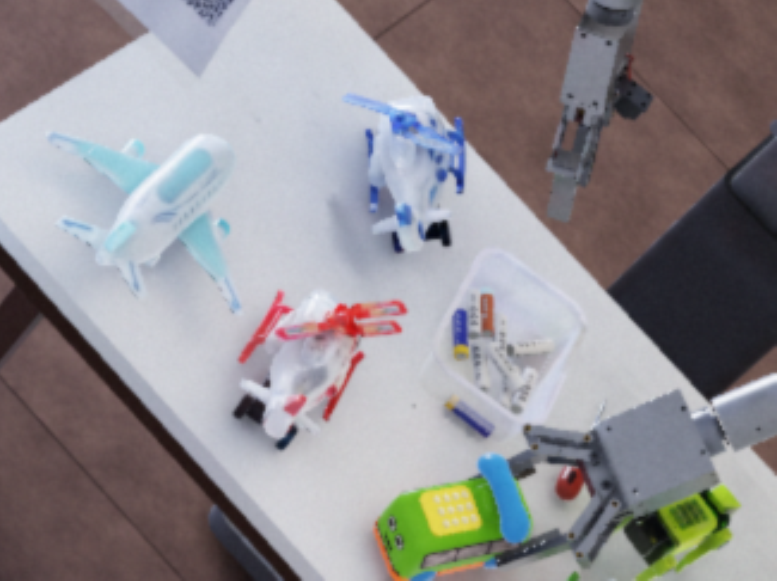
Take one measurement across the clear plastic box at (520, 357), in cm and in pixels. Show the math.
True span ≈ 12.8 cm
Endpoints: (444, 316), (563, 381)
Span in the image = √((563 - 444)² + (381 - 316)²) = 136 px
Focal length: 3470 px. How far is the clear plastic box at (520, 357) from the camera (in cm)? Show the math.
Distance = focal length · true span / span in the image = 3470 · 12.8 / 136 = 326.6 cm
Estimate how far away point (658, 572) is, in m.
3.07
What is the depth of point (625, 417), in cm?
301.5
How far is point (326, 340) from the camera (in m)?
3.00
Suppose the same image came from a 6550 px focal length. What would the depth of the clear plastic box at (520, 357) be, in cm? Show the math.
Distance = focal length · true span / span in the image = 6550 · 12.8 / 136 = 616.5 cm
